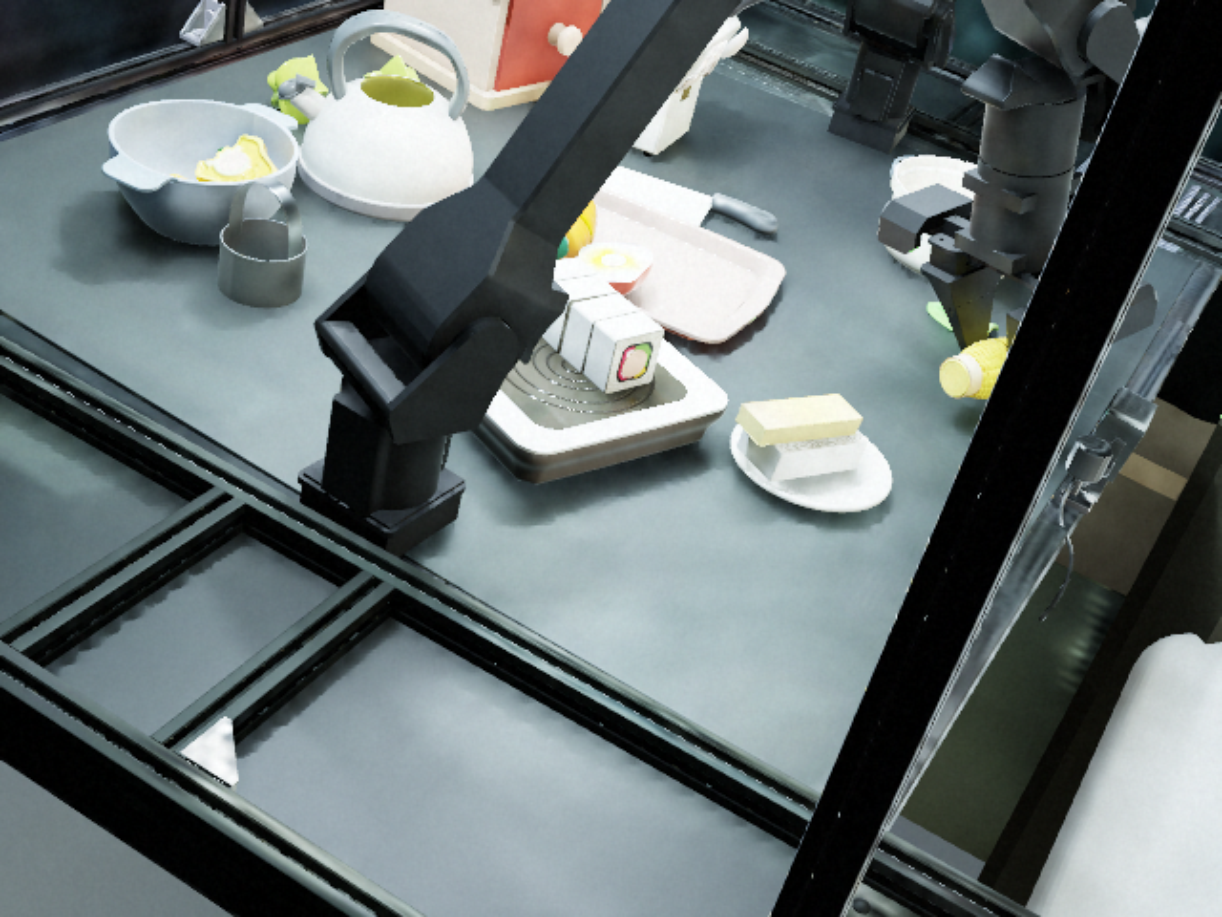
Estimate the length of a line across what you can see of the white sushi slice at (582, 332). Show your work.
True size: about 5.0 cm
Edge pixels: (561, 356), (618, 294)
Apparent size = sqrt((618 - 561)^2 + (356 - 294)^2) = 84 px
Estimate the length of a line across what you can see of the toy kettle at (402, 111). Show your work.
True size: about 12.1 cm
Edge pixels: (304, 138), (469, 94)
Apparent size = sqrt((469 - 304)^2 + (138 - 94)^2) = 171 px
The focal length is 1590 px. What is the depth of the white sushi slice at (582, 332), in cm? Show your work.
Depth = focal length * true size / apparent size = 1590 * 5.0 / 84 = 94.6 cm
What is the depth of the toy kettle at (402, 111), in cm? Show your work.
Depth = focal length * true size / apparent size = 1590 * 12.1 / 171 = 112.5 cm
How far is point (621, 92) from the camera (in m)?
0.736
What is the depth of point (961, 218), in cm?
103.8
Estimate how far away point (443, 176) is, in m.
1.110
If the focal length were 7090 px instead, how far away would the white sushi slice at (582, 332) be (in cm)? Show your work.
Depth = focal length * true size / apparent size = 7090 * 5.0 / 84 = 422.0 cm
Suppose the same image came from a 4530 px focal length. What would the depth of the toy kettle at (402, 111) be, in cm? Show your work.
Depth = focal length * true size / apparent size = 4530 * 12.1 / 171 = 320.5 cm
